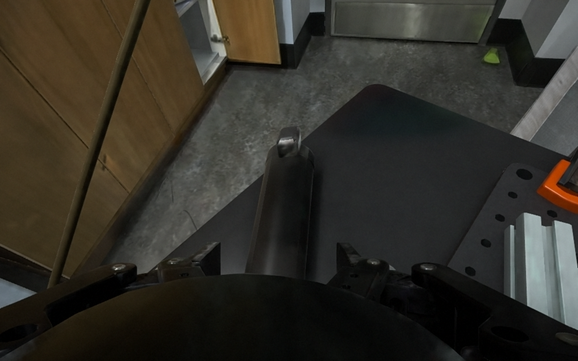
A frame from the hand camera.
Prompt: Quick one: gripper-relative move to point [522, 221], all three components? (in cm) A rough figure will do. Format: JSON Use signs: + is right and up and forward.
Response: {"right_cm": 15, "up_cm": 2, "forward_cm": 1}

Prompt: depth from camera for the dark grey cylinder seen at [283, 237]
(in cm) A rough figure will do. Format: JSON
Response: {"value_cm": 18}

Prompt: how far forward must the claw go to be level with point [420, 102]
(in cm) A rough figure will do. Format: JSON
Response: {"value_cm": 15}

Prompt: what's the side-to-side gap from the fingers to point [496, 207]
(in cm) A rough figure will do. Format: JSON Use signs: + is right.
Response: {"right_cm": 16}

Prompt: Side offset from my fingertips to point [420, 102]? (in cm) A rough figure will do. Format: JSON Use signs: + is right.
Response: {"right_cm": 14}

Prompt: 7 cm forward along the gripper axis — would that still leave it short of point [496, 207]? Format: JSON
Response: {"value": false}

